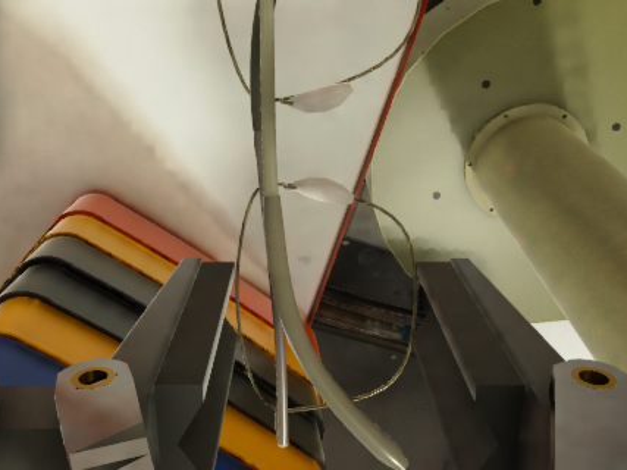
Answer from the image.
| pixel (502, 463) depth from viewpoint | 10.7 centimetres |
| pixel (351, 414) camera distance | 12.5 centimetres |
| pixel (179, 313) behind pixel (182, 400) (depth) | 2.2 centimetres |
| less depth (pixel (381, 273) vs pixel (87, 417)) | pixel (87, 417) |
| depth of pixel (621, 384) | 9.2 centimetres |
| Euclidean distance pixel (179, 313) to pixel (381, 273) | 127.3 centimetres |
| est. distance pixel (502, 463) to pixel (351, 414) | 2.9 centimetres |
